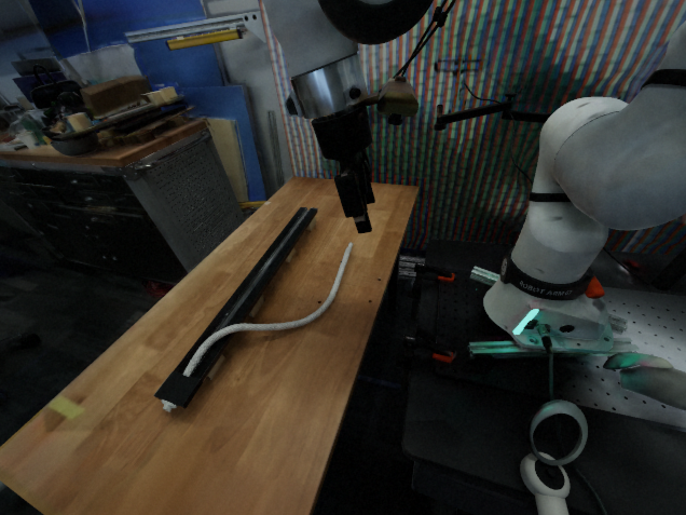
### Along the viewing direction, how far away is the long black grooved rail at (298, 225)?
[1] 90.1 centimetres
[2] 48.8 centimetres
1

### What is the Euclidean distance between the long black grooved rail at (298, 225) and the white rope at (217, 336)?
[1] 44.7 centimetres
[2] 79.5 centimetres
1

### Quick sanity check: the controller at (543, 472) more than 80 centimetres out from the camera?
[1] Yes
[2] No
2

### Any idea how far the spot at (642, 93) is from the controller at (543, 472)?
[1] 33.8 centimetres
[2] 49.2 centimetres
2

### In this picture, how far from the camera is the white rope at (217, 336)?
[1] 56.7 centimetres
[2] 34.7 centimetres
1

